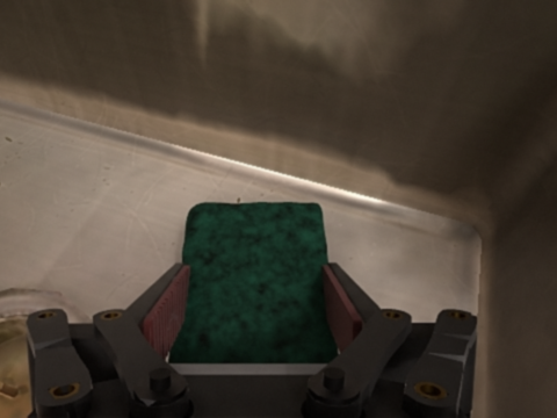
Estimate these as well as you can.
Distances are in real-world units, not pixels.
Input: Compute the norm of the vector from the point at (216, 324) to the point at (11, 381).
Output: ~6.0 inches
Input: Can you tell how far the point at (269, 416) is from the camera?
Output: ~3.1 inches
Input: Determine the distance from the point at (214, 361) to the point at (308, 347).
Output: ~1.6 inches
Input: Let me know whether the point at (384, 410) is farther from the camera than 6 inches.
Output: no
Input: Camera-to-point at (216, 324) range?
Output: ~7.1 inches
Input: What distance separates the point at (325, 305) from the camera?
Output: ~7.4 inches
